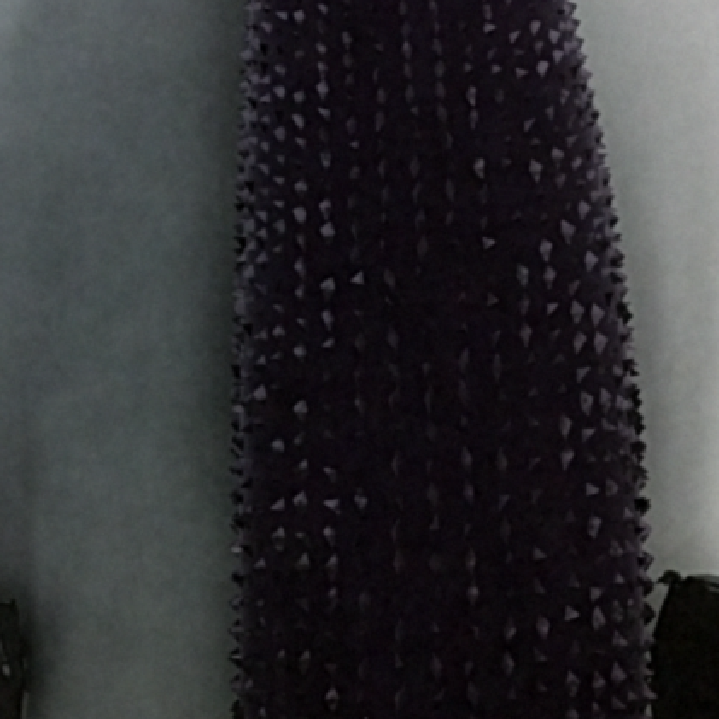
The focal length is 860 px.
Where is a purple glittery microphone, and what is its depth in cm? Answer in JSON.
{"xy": [405, 185], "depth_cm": 7.1}
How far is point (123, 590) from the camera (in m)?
0.087
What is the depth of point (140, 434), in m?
0.096
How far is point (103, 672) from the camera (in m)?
0.082
